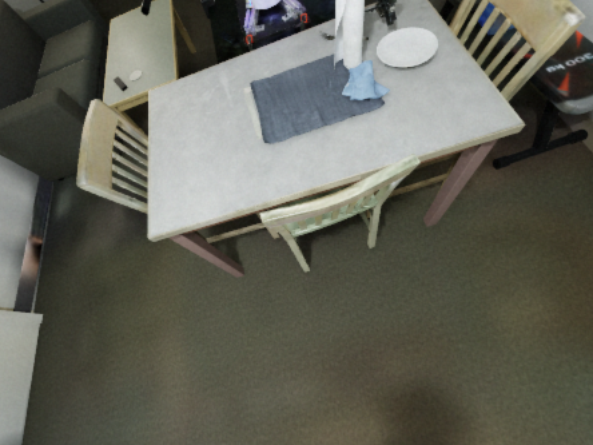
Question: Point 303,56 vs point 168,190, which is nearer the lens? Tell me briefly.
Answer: Point 168,190 is nearer.

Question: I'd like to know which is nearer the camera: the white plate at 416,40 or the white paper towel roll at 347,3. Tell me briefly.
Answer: Looks like the white paper towel roll.

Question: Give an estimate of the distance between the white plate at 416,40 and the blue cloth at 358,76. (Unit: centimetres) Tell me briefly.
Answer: Roughly 25.8 cm in a straight line.

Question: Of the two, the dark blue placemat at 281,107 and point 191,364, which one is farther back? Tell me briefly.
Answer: Point 191,364 lies farther out.

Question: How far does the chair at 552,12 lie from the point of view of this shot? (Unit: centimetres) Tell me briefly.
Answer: 81.4 cm from the camera.

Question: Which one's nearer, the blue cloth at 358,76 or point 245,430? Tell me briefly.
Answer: The blue cloth at 358,76 is closest.

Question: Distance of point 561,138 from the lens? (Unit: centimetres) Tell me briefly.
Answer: Around 154.0 cm.

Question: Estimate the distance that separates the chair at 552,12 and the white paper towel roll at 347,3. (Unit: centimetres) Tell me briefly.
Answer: Around 55.2 cm, point to point.

